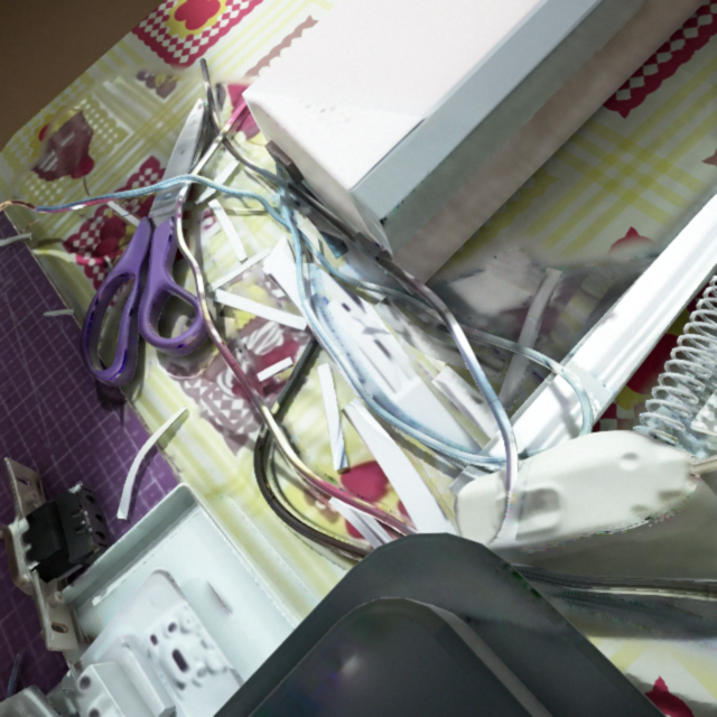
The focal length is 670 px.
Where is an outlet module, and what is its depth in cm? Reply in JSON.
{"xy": [56, 529], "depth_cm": 29.9}
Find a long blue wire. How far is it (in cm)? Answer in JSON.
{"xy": [57, 208], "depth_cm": 37.7}
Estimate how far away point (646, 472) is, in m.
0.213
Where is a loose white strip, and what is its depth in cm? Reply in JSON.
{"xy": [366, 524], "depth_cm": 27.5}
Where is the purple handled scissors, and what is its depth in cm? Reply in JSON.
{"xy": [148, 287], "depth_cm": 35.1}
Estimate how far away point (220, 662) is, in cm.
25.4
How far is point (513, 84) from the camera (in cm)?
24.8
